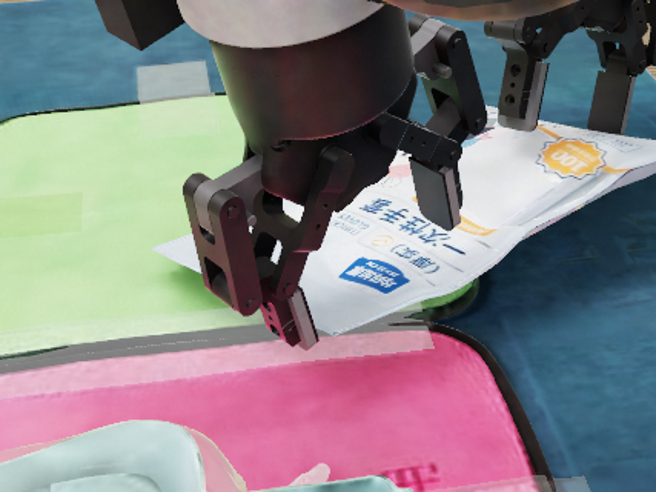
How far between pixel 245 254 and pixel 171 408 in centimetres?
12.3

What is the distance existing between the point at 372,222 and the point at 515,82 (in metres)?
0.106

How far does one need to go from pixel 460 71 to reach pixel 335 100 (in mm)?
95

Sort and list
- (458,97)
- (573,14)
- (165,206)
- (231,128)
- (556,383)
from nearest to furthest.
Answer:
(458,97), (556,383), (573,14), (165,206), (231,128)

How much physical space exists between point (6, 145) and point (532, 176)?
364 mm

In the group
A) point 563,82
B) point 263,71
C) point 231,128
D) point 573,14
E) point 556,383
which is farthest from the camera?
point 563,82

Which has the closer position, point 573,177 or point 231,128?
point 573,177

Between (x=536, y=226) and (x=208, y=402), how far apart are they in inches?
7.53

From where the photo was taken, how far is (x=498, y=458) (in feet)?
1.677

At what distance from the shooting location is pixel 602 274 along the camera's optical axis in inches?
25.06

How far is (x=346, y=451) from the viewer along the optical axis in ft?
1.700

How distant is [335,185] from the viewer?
0.462 metres

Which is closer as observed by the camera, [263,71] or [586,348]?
[263,71]

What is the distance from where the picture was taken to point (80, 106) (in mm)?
839

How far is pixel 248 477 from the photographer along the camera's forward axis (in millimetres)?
506

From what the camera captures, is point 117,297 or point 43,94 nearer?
point 117,297

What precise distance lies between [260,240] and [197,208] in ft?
0.151

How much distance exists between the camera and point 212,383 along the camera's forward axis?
0.558 meters

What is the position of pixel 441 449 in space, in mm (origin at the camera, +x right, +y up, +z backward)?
(51, -91, -517)

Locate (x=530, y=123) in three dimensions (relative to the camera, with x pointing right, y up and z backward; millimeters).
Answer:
(107, 65, -610)

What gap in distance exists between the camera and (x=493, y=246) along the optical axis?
56.6 centimetres

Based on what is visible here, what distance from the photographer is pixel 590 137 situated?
636 mm

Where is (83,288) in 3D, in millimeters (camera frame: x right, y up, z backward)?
(-132, -23, -629)
